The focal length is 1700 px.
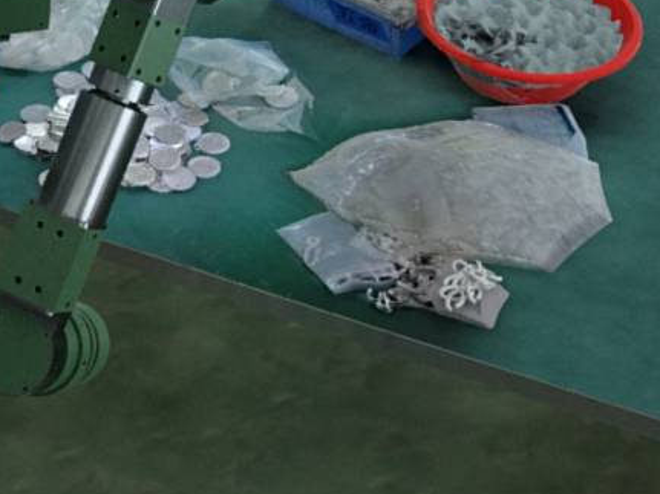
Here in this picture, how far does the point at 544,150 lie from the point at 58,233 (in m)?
0.780

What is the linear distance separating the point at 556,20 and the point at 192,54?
1.588ft

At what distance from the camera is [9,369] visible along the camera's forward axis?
1554 millimetres

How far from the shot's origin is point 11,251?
60.30 inches

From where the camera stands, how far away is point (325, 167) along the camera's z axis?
2074 millimetres

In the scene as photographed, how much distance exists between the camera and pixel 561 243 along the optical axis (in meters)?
2.009

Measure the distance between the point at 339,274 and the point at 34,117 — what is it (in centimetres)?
46.6

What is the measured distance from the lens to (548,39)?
2216 mm

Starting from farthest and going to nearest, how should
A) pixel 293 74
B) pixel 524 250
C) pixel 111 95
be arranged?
pixel 293 74 → pixel 524 250 → pixel 111 95

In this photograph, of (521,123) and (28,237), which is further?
(521,123)

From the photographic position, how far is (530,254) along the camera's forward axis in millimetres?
1981

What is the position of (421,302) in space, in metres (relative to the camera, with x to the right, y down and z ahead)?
(0.103, 0.062, 1.918)

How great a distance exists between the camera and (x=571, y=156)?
2.123m

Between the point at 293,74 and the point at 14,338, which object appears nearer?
the point at 14,338

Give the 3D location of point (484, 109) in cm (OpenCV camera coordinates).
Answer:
(20.1, -17.9, 221.0)

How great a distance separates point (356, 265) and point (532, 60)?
40.9 cm

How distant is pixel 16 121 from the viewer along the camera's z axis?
6.905 ft
